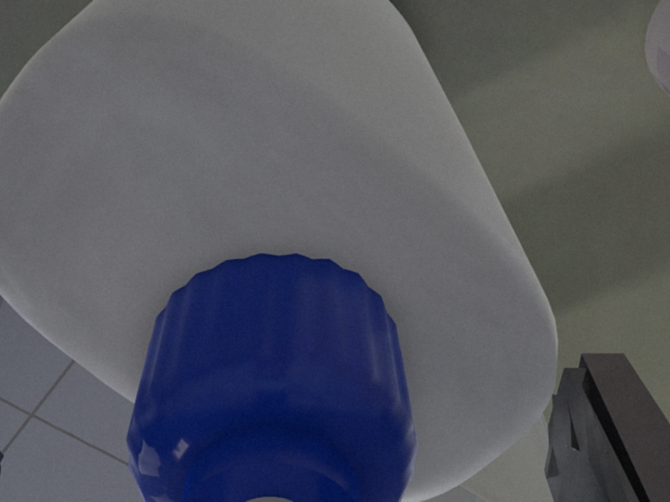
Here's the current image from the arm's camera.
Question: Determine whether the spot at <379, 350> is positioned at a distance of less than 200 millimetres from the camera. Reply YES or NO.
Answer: YES

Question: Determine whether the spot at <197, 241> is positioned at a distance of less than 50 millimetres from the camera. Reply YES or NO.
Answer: NO

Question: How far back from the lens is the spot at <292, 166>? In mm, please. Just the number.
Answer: 101

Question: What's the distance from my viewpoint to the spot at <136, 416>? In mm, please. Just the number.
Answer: 90

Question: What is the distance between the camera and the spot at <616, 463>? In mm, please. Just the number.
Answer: 79

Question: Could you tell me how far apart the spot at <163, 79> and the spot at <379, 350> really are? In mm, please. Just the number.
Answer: 39

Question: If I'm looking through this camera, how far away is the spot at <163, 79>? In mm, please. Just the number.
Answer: 99

